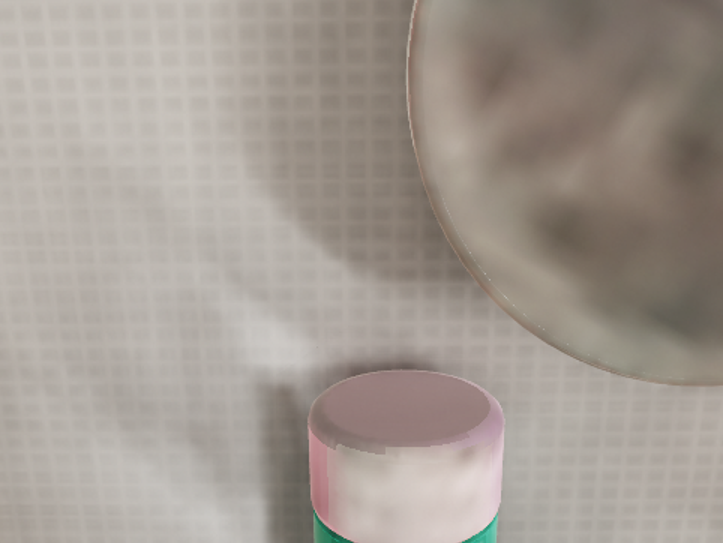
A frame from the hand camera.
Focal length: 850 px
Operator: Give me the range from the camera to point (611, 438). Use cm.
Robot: 13.2 centimeters
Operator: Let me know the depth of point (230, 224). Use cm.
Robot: 12.4 centimeters
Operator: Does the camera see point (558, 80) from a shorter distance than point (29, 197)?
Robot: yes
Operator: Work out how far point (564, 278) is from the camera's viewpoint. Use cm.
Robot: 7.7 centimeters
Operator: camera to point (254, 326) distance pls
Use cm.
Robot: 12.8 centimeters
